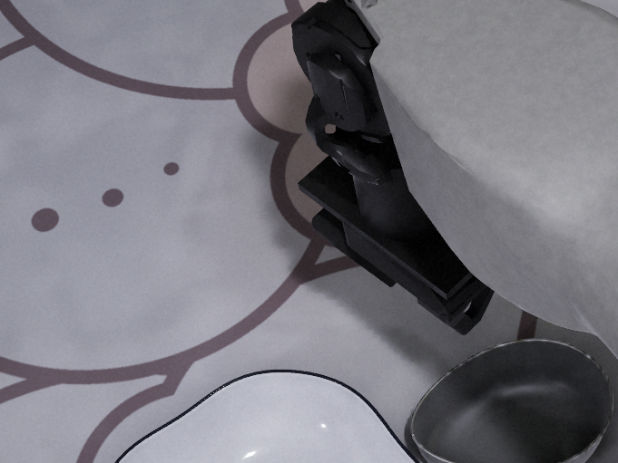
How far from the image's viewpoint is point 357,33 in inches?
28.48

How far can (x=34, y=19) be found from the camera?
122.9cm

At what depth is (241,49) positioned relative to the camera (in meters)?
1.197

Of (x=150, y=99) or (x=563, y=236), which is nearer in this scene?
(x=563, y=236)

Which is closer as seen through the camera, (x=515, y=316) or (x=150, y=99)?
(x=515, y=316)

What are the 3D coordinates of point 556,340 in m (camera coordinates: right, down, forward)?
(0.151, 0.066, 1.054)

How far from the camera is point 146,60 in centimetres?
120.0

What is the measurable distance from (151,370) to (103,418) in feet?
0.137

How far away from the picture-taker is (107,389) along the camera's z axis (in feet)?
3.501

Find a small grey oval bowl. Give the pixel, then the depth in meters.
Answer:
(548,431), 1.022 meters

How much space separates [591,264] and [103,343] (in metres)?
0.519

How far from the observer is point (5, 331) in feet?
3.596

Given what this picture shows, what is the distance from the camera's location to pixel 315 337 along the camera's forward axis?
107.2 cm

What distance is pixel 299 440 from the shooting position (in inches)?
40.40

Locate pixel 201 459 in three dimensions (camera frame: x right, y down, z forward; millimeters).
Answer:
(-63, 135, 1021)

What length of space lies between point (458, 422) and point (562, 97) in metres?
0.412

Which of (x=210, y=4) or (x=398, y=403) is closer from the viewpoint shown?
(x=398, y=403)

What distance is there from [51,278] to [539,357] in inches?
12.52
